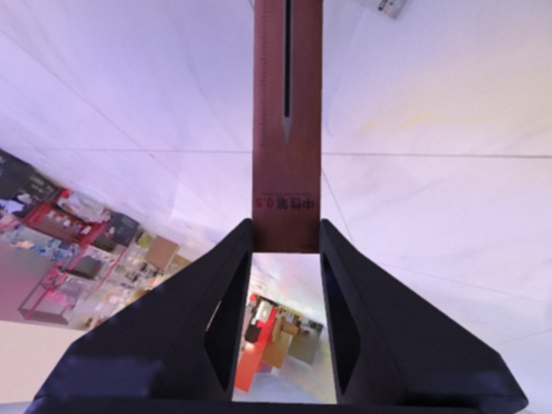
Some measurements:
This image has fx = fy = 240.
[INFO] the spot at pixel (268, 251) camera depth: 12cm
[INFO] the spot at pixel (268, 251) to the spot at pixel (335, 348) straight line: 5cm
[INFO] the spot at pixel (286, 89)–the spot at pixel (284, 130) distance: 2cm
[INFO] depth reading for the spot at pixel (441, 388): 4cm
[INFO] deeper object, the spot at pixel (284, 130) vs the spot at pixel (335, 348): the spot at pixel (284, 130)
